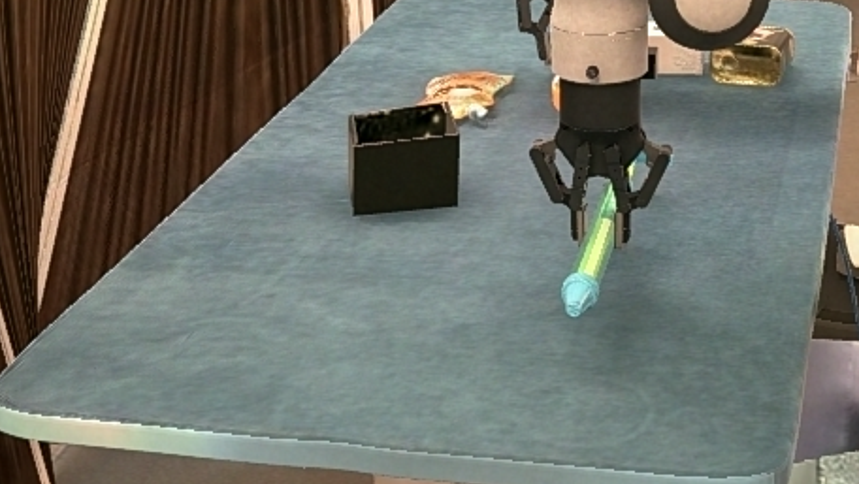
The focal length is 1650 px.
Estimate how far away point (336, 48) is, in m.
2.74
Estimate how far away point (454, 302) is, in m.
1.56
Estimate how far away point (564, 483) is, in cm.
128.7
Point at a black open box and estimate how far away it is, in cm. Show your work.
Pixel: (405, 166)
Edge pixels: (348, 163), (459, 153)
Size in pixels = sqrt((459 - 348)^2 + (163 - 153)^2) = 111 px
Physical size: about 11.9 cm
Depth = focal length * physical size / size in pixels = 1650 * 11.9 / 111 = 176.9 cm
